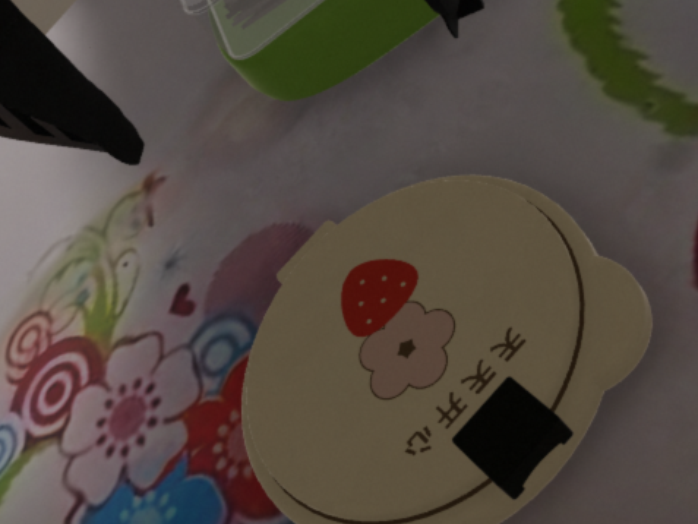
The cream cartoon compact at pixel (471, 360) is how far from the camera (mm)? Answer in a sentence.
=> I'd estimate 186 millimetres.
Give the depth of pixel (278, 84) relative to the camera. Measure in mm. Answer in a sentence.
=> I'd estimate 268 millimetres.
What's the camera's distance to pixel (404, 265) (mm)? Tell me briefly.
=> Close to 208 millimetres.
